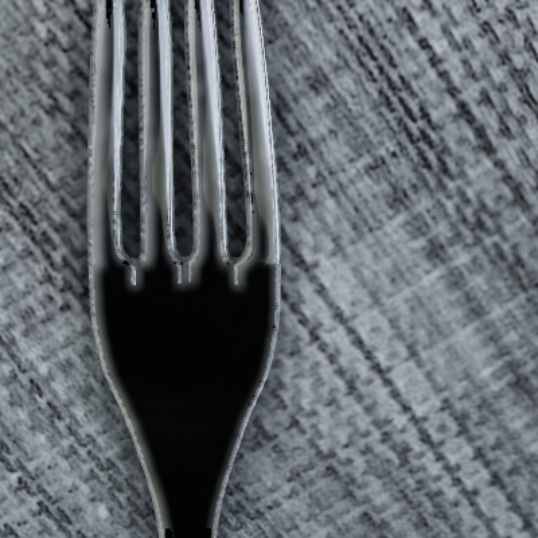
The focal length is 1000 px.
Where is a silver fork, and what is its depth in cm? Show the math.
Location: (213, 346)
Endpoints: (88, 268), (280, 268)
Span in pixels = 280 - 88 = 192 px
Real span ≈ 2.3 cm
Depth = focal length · real span / span in pixels = 1000 · 2.3 / 192 = 12.0 cm
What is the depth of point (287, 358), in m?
0.129
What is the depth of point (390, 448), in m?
0.132
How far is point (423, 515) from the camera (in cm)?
13.5
